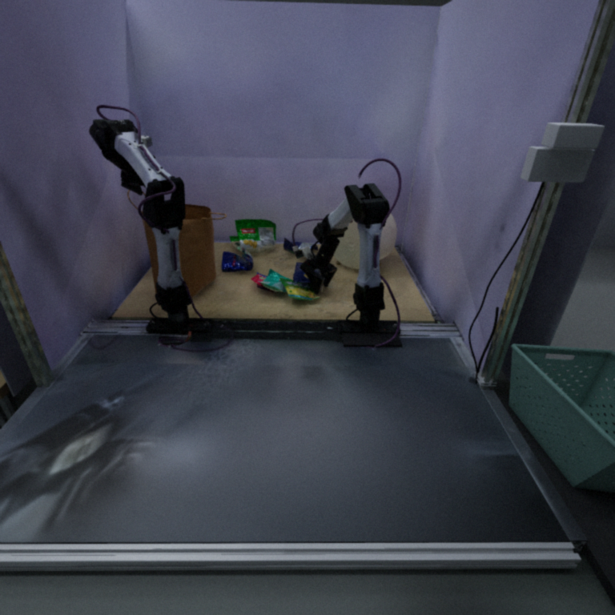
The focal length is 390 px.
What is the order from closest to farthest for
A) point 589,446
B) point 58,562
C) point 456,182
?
point 58,562 → point 589,446 → point 456,182

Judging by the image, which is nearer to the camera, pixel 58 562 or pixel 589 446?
pixel 58 562

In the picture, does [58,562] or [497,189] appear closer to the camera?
[58,562]

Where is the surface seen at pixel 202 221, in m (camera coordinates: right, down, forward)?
(-0.351, -0.287, 1.294)

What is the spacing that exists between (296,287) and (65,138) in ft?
2.770

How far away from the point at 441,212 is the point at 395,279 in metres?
0.320

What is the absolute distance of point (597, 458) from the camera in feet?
2.366

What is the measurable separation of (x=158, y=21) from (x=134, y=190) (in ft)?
2.525

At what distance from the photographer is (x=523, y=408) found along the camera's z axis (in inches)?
36.68

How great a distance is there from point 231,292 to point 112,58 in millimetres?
933

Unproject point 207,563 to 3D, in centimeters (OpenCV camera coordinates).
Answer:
(-16.9, 43.0, 65.3)

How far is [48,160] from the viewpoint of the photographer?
1.049 meters

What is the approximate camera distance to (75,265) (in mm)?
1184

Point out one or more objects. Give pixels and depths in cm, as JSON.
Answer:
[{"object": "dark blue chilli chip bag", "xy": [229, 258], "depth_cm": 165.4}, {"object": "basket", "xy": [584, 457], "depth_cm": 75.5}]

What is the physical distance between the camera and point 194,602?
0.632 meters

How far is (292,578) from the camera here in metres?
0.666

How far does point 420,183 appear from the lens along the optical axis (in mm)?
1686

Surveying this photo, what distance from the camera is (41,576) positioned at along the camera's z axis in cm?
66.0
